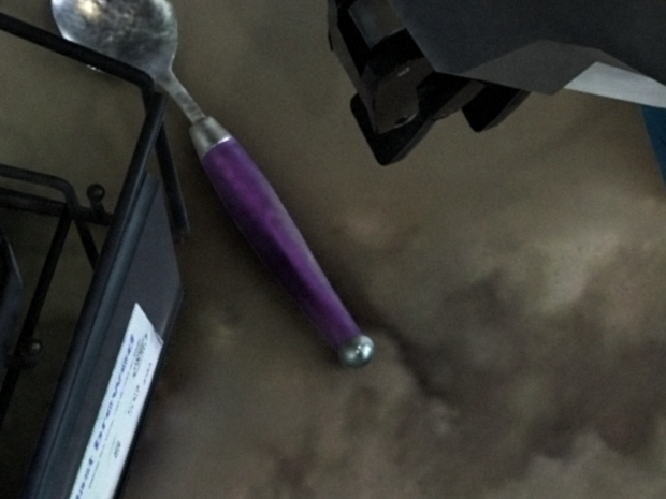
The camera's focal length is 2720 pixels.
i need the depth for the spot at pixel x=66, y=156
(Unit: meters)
Roughly 0.872 m

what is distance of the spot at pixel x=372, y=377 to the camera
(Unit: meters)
Roughly 0.839 m

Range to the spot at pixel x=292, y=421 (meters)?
Roughly 0.835 m

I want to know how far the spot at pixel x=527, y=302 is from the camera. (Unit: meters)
Roughly 0.845 m

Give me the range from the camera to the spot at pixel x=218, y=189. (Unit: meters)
Roughly 0.854 m

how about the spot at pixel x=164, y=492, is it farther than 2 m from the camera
No

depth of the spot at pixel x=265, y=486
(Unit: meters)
Roughly 0.828 m

